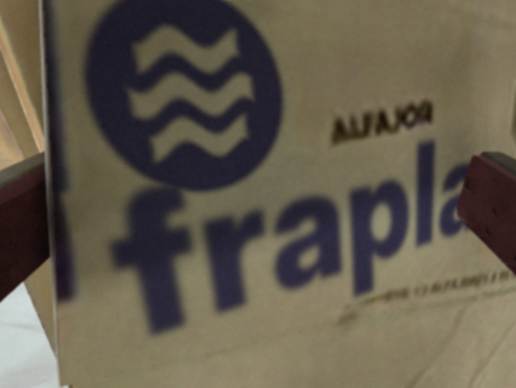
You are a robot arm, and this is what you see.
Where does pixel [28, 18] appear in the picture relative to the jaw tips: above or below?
above

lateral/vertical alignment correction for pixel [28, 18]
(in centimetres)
6.9 to the left; 3.8 up

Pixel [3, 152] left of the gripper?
yep

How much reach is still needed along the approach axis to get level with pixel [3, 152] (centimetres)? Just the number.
8.1

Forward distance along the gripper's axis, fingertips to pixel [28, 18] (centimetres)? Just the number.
2.0

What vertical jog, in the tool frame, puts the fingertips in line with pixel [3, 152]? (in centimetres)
2.5 down

